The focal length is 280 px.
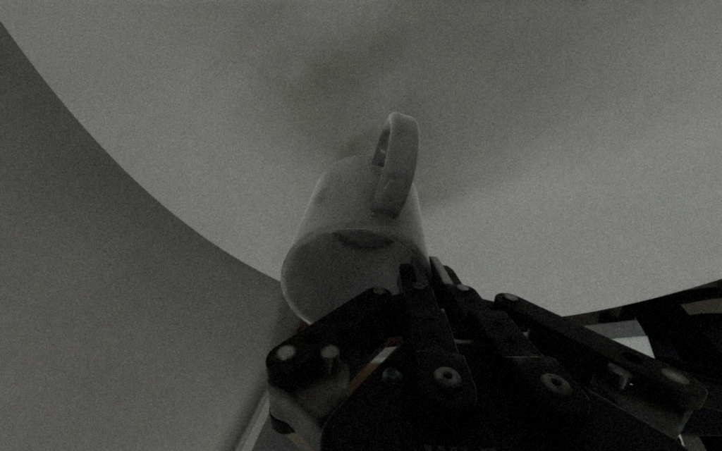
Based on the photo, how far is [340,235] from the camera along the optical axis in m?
0.233

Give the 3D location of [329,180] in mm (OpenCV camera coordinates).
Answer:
(-20, -28, 176)

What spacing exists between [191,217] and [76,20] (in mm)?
262

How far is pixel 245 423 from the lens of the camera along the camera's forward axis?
0.671 m

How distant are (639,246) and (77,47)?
2.161ft

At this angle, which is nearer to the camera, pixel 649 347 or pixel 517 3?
pixel 517 3

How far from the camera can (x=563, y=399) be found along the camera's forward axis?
63 mm

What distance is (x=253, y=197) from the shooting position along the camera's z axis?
0.391 metres

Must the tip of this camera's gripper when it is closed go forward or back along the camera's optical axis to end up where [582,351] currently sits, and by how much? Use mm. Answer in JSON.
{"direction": "back", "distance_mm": 77}

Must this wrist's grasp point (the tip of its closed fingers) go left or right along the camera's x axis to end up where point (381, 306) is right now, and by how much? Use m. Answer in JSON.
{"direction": "left", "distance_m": 0.028}

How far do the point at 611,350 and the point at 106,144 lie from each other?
57.7 centimetres

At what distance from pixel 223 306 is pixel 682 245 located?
2.730 feet

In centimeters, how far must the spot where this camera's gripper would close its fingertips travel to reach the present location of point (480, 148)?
16.4

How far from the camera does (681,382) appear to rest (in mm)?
77

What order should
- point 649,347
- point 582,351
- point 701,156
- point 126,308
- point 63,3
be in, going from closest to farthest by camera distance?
point 582,351 → point 701,156 → point 63,3 → point 649,347 → point 126,308

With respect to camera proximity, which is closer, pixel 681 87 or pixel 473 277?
pixel 681 87

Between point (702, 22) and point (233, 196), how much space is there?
1.556 ft

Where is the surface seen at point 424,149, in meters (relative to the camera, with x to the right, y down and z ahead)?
(0.065, -0.079, 0.284)

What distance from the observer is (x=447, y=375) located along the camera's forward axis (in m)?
0.067

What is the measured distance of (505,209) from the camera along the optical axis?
0.300m

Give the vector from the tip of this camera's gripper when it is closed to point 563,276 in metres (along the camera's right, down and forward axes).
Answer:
(0.206, 0.034, 0.162)

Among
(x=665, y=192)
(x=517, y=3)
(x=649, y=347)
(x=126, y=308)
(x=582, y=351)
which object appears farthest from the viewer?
(x=126, y=308)

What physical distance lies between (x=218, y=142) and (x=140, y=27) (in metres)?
0.128

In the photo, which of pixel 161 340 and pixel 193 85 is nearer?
pixel 193 85

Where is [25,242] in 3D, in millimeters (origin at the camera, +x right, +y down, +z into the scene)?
(-590, 29, 486)

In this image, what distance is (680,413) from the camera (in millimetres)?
75

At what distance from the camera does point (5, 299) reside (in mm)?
450
